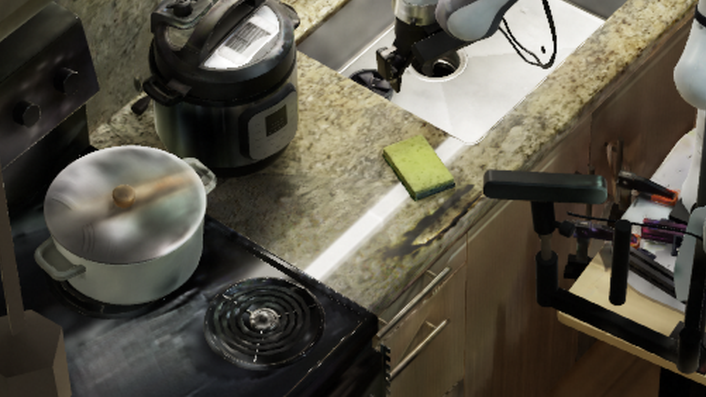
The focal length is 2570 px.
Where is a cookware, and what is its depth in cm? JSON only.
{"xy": [233, 42], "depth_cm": 406.0}
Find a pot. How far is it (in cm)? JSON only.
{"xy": [102, 286], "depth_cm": 386.3}
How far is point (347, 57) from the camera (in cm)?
458.5
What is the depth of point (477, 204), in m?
4.123
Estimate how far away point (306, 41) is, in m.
4.456
